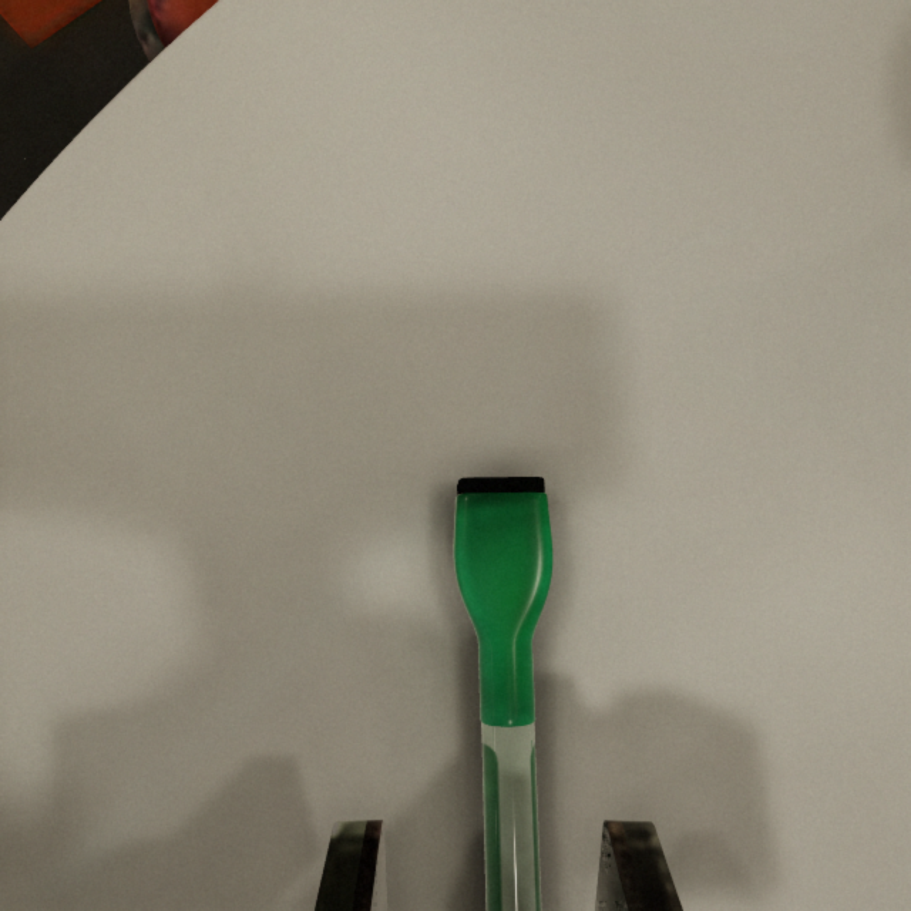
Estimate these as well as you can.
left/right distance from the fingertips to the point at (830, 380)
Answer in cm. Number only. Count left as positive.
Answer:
-7.9
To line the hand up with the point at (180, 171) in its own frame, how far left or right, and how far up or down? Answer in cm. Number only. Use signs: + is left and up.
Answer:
(7.3, 10.6)
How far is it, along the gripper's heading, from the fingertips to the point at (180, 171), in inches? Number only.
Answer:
3.9
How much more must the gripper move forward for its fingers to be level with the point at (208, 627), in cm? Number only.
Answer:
4.4
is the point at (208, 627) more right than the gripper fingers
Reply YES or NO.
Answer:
NO.
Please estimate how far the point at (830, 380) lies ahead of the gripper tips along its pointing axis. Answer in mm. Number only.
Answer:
70
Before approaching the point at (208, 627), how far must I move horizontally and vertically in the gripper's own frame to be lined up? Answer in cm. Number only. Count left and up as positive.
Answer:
(5.8, 1.3)
